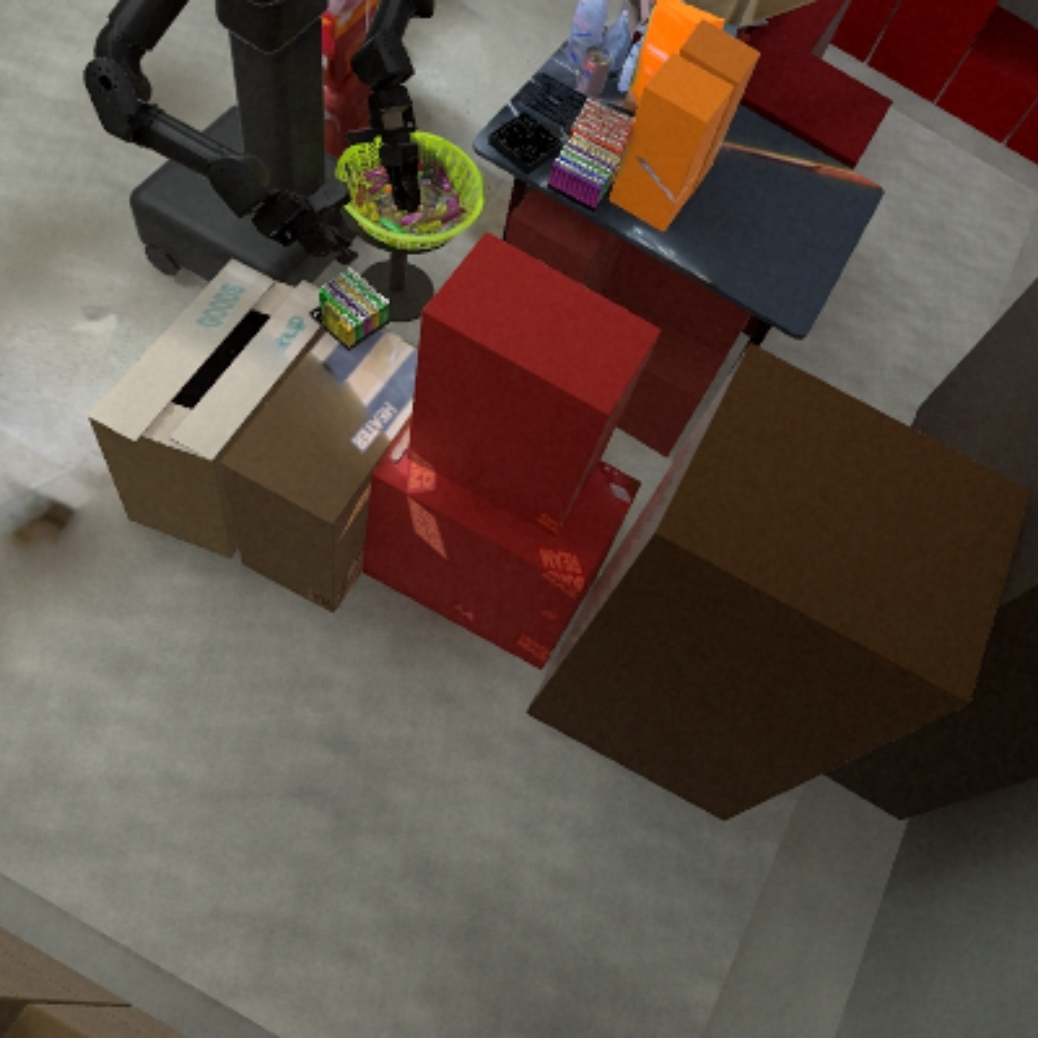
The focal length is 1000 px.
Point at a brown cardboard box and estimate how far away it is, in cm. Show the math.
Location: (294, 522)
Edges: (244, 433), (370, 473)
Span in the image = √((370 - 244)² + (473 - 433)²) = 132 px
True span ≈ 26.8 cm
Depth = focal length × true span / span in the image = 1000 × 26.8 / 132 = 203.0 cm
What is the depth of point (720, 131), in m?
2.232
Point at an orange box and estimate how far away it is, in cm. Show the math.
Location: (673, 144)
Edges: (635, 217), (697, 66)
Span in the image = √((697 - 635)² + (217 - 66)²) = 163 px
True span ≈ 35.2 cm
Depth = focal length × true span / span in the image = 1000 × 35.2 / 163 = 216.0 cm
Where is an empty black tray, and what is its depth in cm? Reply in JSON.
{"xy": [535, 125], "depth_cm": 231.1}
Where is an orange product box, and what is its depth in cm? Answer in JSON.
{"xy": [722, 55], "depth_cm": 213.1}
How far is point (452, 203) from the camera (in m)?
2.599
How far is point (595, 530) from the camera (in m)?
2.182
